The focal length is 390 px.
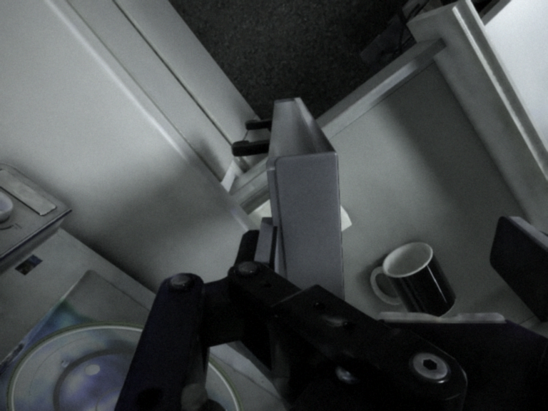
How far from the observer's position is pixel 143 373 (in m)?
0.077

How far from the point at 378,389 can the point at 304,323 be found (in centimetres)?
2.0

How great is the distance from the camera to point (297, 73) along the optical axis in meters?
1.212

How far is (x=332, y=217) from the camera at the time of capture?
0.141 m

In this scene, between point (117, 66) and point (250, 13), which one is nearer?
point (117, 66)

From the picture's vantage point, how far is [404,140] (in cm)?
57.9

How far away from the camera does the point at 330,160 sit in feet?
0.438

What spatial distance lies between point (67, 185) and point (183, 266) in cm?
14.8

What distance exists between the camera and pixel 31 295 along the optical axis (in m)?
0.321

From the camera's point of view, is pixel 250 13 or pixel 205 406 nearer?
pixel 205 406

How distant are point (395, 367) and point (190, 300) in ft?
0.177

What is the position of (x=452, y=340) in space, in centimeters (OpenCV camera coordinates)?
(4.0, 3.0, 8.6)

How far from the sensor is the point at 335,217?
0.141m

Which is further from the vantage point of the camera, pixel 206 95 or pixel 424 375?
pixel 206 95

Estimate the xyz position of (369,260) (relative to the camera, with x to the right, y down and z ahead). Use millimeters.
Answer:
(160, 92, 648)

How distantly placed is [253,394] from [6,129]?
38.5 cm

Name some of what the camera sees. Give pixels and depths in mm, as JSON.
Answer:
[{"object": "mug", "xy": [418, 287], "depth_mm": 573}]

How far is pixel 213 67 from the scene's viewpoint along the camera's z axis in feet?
3.200
